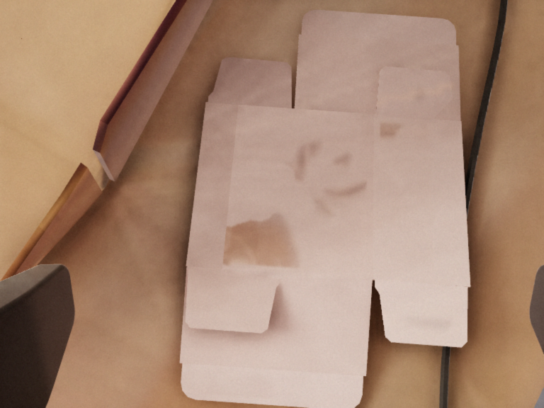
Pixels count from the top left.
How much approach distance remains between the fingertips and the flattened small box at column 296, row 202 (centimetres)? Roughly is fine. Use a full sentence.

In the pointing direction, the distance still to close between the jaws and the flattened small box at column 296, row 202 is 16 cm.

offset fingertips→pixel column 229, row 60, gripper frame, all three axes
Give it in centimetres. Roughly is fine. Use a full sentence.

In the tool frame, pixel column 229, row 60 is offset from the fingertips by 3 cm left, 1 cm up and 21 cm forward.

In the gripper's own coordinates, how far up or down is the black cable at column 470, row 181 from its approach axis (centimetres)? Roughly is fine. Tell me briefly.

It's 4 cm down.

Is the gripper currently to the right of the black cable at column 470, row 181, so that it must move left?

no

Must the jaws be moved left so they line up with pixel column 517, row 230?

no

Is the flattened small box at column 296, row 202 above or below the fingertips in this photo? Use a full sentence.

In the photo, the flattened small box at column 296, row 202 is above the fingertips.

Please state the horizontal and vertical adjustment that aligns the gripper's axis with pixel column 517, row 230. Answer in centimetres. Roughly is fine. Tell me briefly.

The gripper should go 11 cm right and 6 cm down.

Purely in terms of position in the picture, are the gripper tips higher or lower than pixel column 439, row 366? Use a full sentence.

In the picture, the gripper tips appear higher than pixel column 439, row 366.

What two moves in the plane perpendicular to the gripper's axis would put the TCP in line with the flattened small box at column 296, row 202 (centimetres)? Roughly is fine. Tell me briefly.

Move 1 cm right and 5 cm down.

